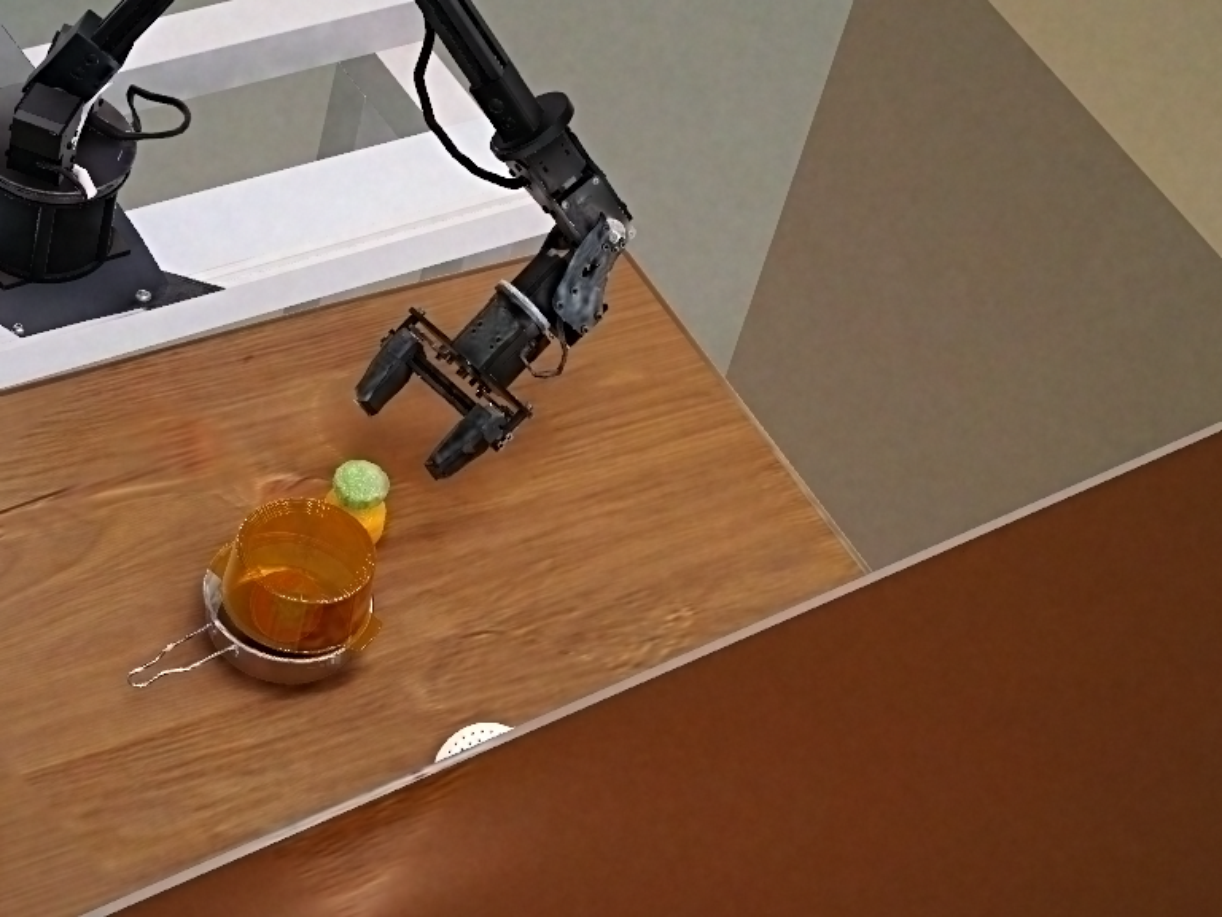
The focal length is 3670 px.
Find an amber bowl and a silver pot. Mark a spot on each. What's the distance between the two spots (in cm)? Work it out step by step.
Amber bowl: at (323, 591), depth: about 200.4 cm
Silver pot: at (274, 661), depth: about 202.5 cm
Gap in the image plane: about 4.9 cm
Depth gap = 202.5 - 200.4 = 2.1 cm
Straight-line distance = sqrt(gap in the image plane^2 + depth gap^2) = sqrt(4.9^2 + 2.1^2) = 5.3 cm
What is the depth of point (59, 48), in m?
2.116
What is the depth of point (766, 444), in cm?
225.9
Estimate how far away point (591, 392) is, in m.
2.258
